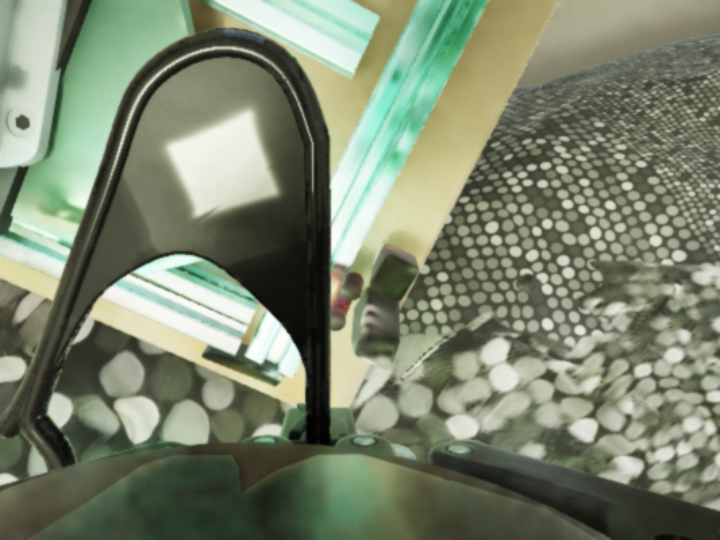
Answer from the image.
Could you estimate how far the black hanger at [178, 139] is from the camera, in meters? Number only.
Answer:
0.114
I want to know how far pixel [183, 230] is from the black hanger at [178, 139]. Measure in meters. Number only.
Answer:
0.019
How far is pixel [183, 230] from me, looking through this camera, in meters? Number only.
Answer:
0.120
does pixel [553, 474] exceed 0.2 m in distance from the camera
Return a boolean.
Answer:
False
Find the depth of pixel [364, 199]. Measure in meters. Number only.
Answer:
0.377
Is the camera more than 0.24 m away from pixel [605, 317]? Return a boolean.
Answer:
True
